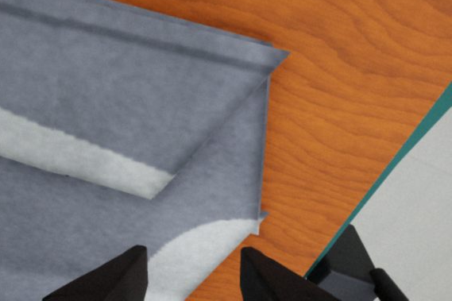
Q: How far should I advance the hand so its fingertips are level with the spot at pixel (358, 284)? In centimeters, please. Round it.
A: 16 cm
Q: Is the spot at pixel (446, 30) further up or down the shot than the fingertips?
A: up
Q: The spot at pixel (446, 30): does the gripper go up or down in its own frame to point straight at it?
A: up
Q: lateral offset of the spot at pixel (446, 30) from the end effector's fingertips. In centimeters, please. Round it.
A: right 7 cm
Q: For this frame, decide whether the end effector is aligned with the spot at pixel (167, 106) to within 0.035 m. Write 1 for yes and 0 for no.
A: 0
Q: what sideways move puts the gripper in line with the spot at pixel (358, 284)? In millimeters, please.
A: right 131 mm
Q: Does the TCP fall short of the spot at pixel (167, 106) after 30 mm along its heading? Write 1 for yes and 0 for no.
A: 0
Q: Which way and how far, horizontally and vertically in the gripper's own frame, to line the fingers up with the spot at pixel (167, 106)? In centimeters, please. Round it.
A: left 1 cm and up 5 cm
